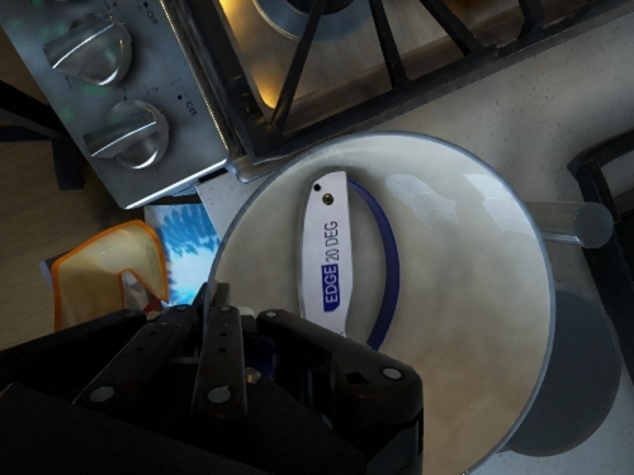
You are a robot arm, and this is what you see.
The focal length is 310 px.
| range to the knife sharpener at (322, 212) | 7.7 inches |
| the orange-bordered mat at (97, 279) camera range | 30.6 inches |
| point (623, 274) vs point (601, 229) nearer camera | point (601, 229) |
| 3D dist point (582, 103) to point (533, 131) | 2.5 inches |
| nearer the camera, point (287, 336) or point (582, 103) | point (287, 336) |
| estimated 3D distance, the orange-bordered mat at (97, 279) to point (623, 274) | 39.1 inches |
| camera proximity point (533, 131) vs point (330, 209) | point (330, 209) |
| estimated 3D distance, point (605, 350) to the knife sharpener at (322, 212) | 11.5 inches |
